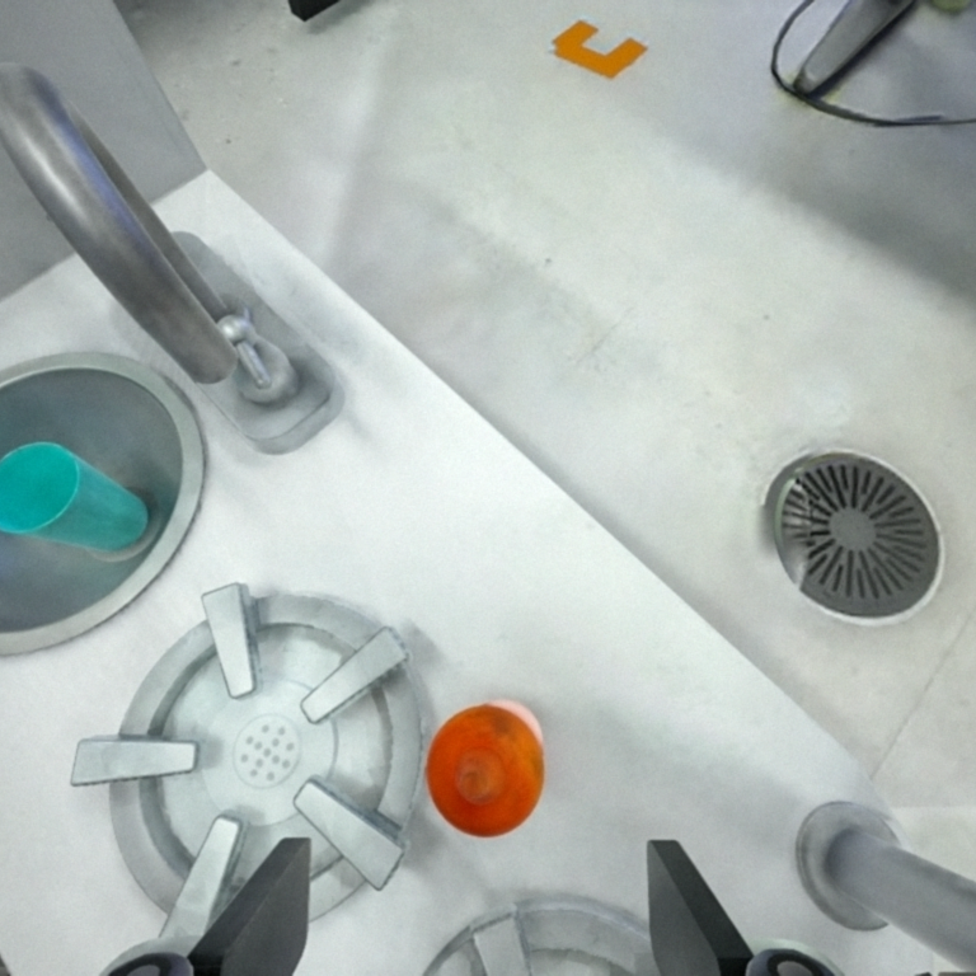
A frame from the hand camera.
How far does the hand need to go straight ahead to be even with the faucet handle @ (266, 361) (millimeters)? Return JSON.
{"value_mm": 114}
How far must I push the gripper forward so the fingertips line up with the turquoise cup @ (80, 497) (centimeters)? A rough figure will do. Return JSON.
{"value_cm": 15}
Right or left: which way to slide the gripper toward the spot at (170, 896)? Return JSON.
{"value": "left"}
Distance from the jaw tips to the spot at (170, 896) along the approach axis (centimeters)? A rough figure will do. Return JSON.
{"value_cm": 10}
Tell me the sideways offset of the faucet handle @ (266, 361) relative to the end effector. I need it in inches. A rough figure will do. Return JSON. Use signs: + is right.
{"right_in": -4}
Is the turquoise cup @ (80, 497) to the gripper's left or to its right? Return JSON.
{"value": "left"}
